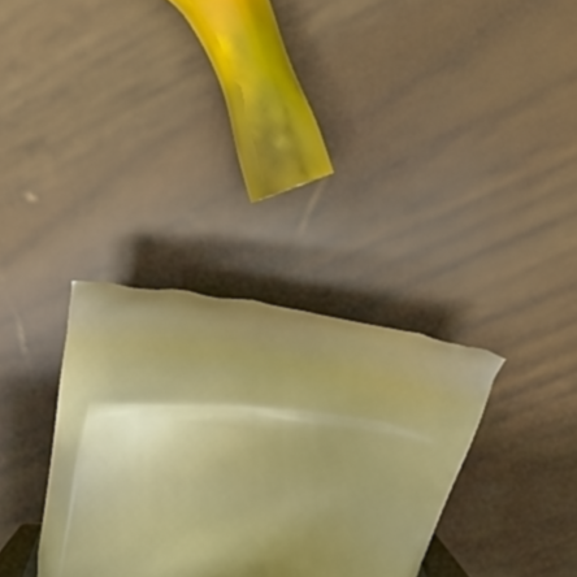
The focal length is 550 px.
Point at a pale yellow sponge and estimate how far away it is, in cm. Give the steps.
Position in the image: (191, 486)
Opposite edges: (45, 505), (424, 552)
Apparent size = √((424 - 45)² + (552 - 505)²) = 382 px
Actual size ≈ 6.8 cm
Distance from the camera = focal length · actual size / apparent size = 550 · 6.8 / 382 = 9.8 cm
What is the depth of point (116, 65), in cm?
9.9
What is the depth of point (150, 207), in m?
0.108
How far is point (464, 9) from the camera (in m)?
0.092
